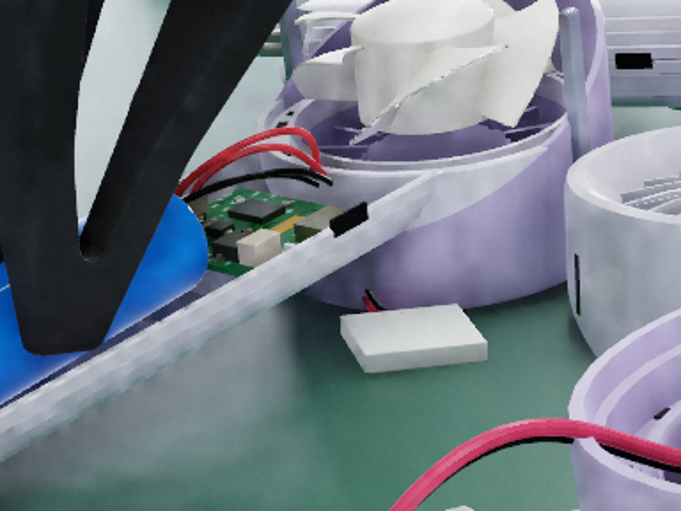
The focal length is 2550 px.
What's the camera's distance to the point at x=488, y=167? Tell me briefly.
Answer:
Estimated at 427mm.
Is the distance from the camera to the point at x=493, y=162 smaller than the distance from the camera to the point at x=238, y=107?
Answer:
yes
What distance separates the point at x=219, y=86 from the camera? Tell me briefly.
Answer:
Roughly 385mm from the viewpoint.
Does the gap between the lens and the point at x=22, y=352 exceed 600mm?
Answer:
no
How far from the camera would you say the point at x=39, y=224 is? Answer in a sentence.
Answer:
That's 367mm.
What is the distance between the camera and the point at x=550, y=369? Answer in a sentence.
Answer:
It's about 409mm away.
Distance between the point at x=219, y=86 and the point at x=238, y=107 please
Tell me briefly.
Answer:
Looks like 200mm.
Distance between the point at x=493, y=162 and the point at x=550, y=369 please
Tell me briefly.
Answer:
Around 40mm, point to point.
